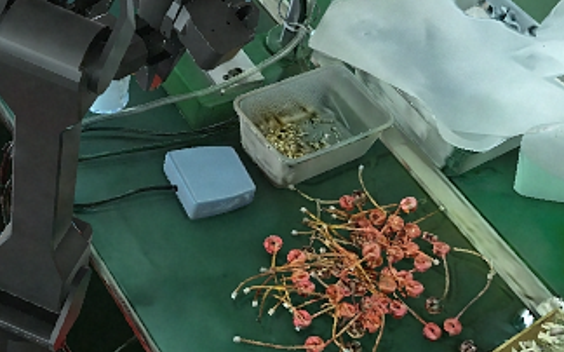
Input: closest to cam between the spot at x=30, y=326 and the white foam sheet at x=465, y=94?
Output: spot at x=30, y=326
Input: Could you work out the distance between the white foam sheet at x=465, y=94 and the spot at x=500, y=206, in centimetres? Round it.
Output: 14
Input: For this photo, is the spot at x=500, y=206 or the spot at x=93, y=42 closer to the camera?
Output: spot at x=93, y=42
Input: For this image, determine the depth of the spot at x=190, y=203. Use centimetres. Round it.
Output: 113
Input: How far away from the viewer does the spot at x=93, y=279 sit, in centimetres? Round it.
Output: 194
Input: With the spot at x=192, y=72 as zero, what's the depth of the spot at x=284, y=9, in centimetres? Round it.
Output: 19
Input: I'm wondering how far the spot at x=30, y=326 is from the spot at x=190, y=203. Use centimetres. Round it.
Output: 28
